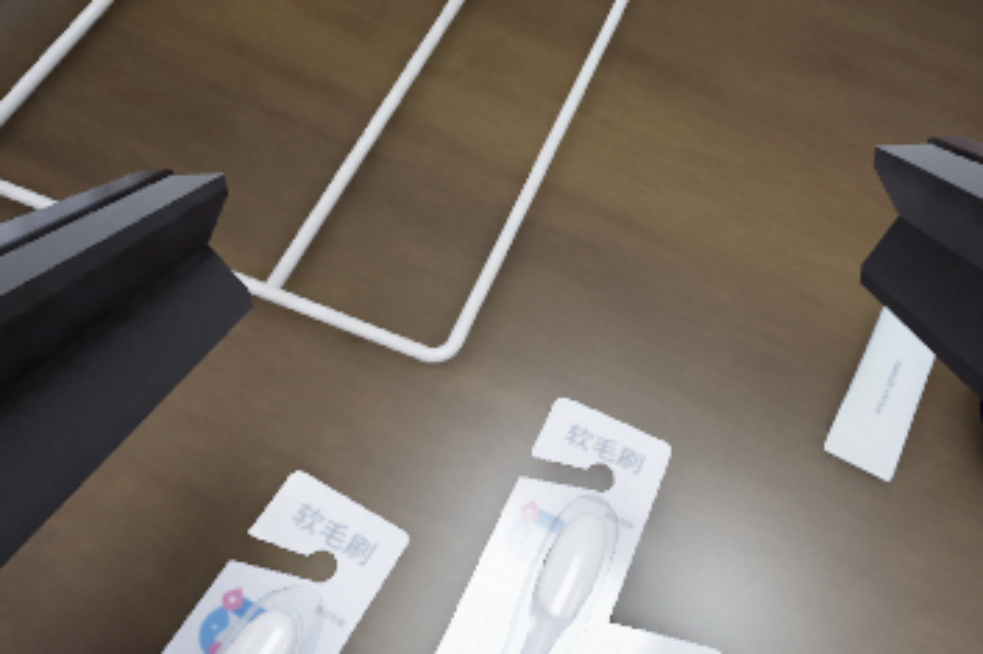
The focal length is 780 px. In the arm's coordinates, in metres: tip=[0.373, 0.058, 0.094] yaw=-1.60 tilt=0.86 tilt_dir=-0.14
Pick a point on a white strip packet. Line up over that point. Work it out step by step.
White strip packet: at (881, 429)
Where the gripper would land: (514, 444)
Gap right in the image ≈ 0.123 m
Gap up in the image ≈ 0.004 m
Image right, in the arm's axes = (cos(yaw), sin(yaw)) = (cos(-1.60), sin(-1.60)) = (-0.029, -1.000)
Image up, in the arm's axes = (-sin(yaw), cos(yaw)) = (1.000, -0.029)
Move = gap right * image right + gap up * image up = 0.123 * (-0.029, -1.000) + 0.004 * (1.000, -0.029) = (0.000, -0.123) m
Goal = tip + move = (0.373, 0.058) + (0.000, -0.123) = (0.373, -0.065) m
Length of the move = sqrt(0.000^2 + (-0.123)^2) = 0.123 m
Lined up already (within 0.02 m)? 0.123 >= 0.02, so no
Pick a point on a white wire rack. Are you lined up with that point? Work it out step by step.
White wire rack: at (277, 282)
Where the gripper would land: (514, 444)
Gap right in the image ≈ -0.079 m
Gap up in the image ≈ 0.054 m
Image right, in the arm's axes = (cos(yaw), sin(yaw)) = (cos(-1.60), sin(-1.60)) = (-0.029, -1.000)
Image up, in the arm's axes = (-sin(yaw), cos(yaw)) = (1.000, -0.029)
Move = gap right * image right + gap up * image up = -0.079 * (-0.029, -1.000) + 0.054 * (1.000, -0.029) = (0.056, 0.077) m
Goal = tip + move = (0.373, 0.058) + (0.056, 0.077) = (0.429, 0.135) m
Length of the move = sqrt(0.056^2 + 0.077^2) = 0.095 m
Lined up (within 0.02 m)? 0.095 >= 0.02, so no
